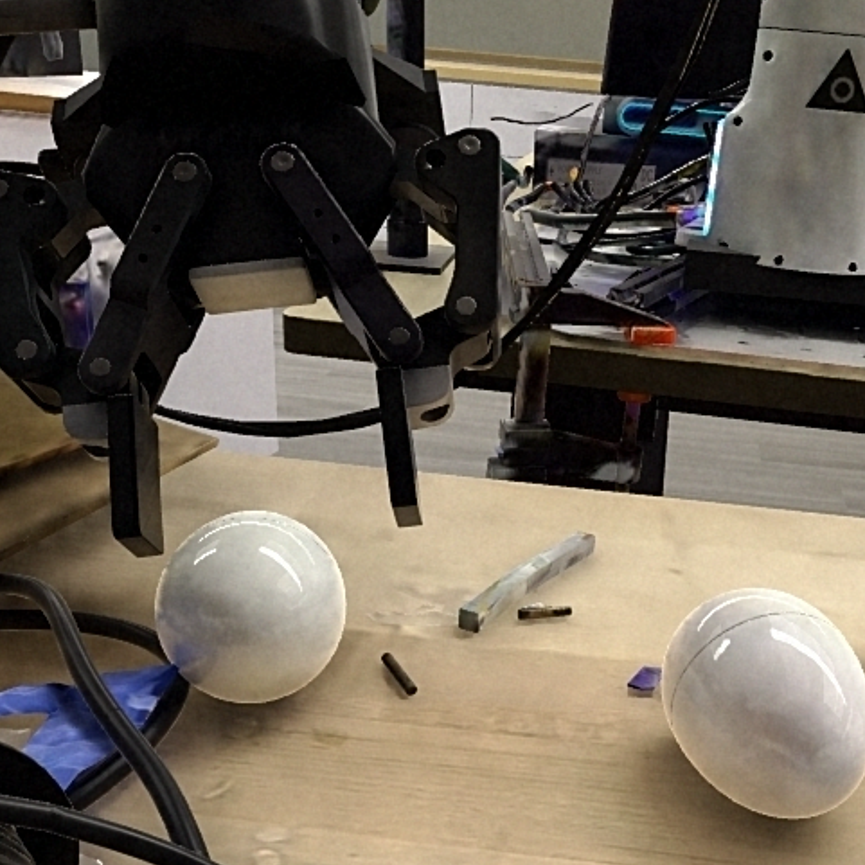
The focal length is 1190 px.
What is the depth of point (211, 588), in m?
0.27
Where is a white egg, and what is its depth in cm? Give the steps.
Location: (265, 581)
Opposite edges: (249, 510), (249, 703)
Apparent size = 703 - 510 = 193 px
Physical size ~ 4.7 cm
Depth = focal length * physical size / apparent size = 1190 * 4.7 / 193 = 29.0 cm
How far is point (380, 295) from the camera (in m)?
0.31
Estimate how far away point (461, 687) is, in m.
0.31
